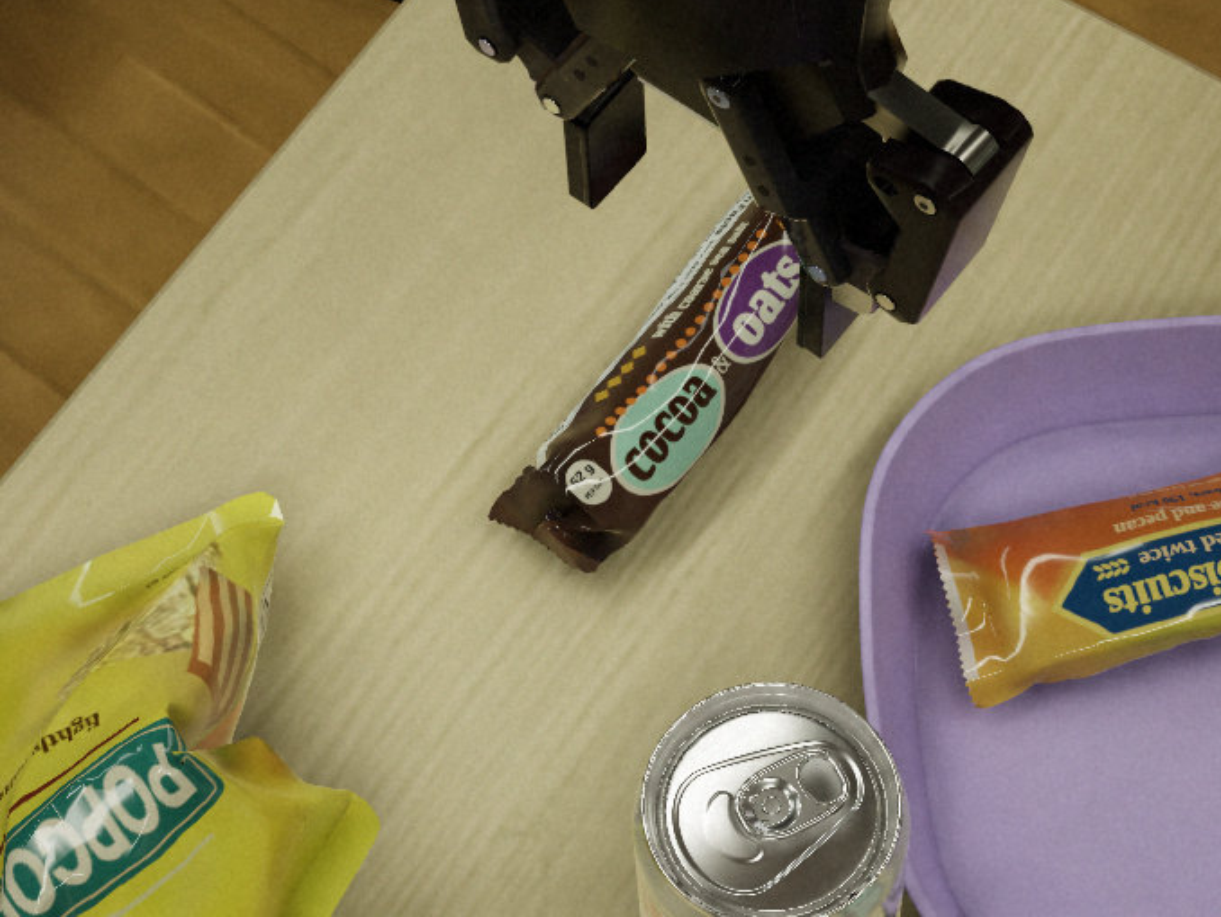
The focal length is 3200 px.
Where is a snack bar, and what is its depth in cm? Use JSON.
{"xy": [721, 334], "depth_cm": 78.9}
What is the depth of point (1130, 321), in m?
0.79
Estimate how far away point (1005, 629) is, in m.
0.76
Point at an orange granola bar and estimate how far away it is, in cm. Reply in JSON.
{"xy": [1095, 559], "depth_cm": 76.1}
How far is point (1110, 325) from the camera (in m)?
0.79
